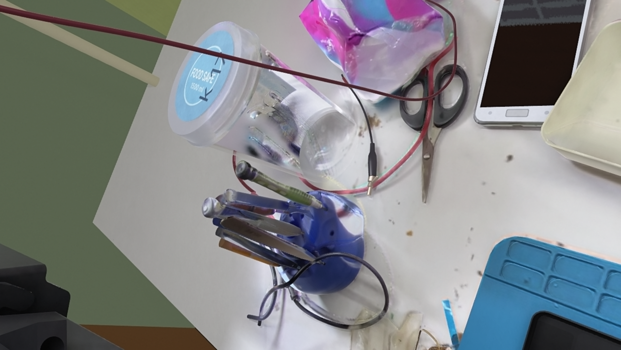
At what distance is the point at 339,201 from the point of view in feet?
1.222

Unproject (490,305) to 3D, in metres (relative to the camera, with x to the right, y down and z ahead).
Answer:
(0.128, 0.092, 0.276)

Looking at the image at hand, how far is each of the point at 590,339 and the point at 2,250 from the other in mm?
321

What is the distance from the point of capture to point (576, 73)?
24.7 centimetres

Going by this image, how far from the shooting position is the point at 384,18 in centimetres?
34.0

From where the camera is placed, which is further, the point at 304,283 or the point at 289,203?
the point at 289,203

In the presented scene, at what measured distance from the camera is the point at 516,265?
0.896 feet

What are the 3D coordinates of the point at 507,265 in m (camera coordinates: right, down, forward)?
(0.141, 0.064, 0.277)

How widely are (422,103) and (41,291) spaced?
31.6cm

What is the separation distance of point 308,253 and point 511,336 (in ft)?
0.506

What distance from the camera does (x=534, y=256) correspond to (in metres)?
0.268

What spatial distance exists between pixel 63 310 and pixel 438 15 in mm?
338

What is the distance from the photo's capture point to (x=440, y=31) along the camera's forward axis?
1.114ft

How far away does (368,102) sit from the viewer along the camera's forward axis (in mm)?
407

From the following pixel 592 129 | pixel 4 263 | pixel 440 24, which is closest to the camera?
pixel 4 263

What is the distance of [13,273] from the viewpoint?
6.24 inches

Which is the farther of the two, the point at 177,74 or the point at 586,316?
the point at 177,74

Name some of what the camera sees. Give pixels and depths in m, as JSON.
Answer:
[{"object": "green screwdriver", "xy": [307, 200], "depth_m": 0.329}, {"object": "thin dark red wire", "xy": [102, 29], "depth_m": 0.160}, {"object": "tweezers", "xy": [237, 222], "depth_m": 0.247}, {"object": "black handled scissors", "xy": [451, 113], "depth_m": 0.337}, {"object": "black cord", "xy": [387, 300], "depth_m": 0.318}, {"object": "clear plastic jar", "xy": [277, 131], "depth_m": 0.332}]
